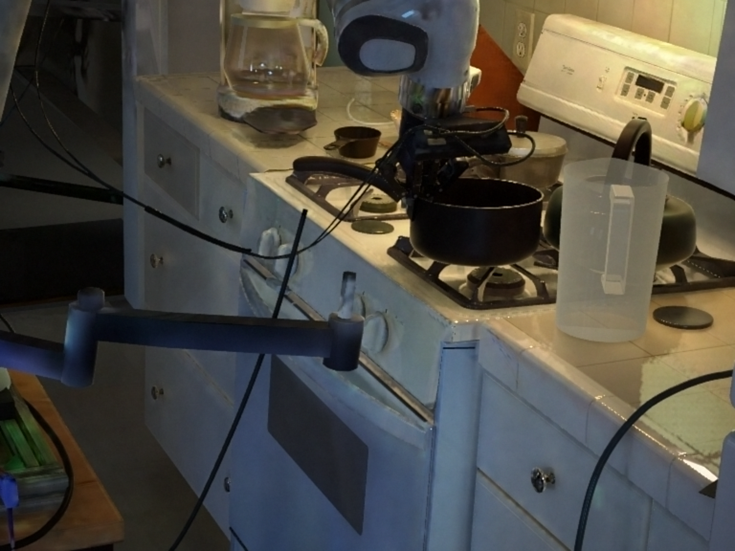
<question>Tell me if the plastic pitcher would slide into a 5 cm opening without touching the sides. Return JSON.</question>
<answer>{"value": false}</answer>
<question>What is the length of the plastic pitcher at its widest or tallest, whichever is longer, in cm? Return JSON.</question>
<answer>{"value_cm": 24}</answer>
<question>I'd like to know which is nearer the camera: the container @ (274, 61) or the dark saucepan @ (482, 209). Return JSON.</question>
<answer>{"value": "dark saucepan"}</answer>
